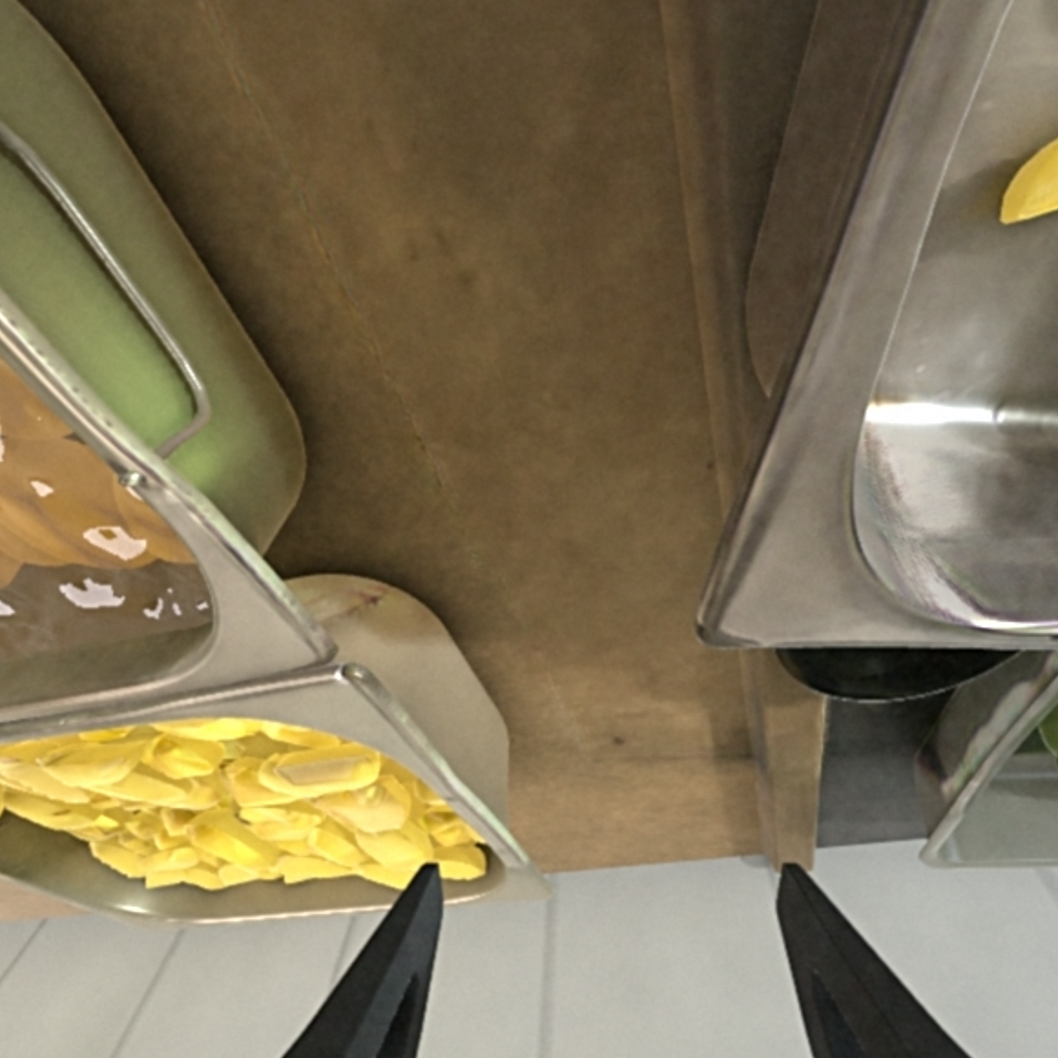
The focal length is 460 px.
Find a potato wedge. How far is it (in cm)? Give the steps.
Pixel: (307, 768)
Endpoints: (275, 766), (378, 766)
Span in pixels = 378 - 275 = 103 px
True span ≈ 5.1 cm
Distance = focal length × true span / span in pixels = 460 × 5.1 / 103 = 22.8 cm
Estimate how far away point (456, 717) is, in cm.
26.5
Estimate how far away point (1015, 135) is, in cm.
14.3
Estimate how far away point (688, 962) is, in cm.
46.2
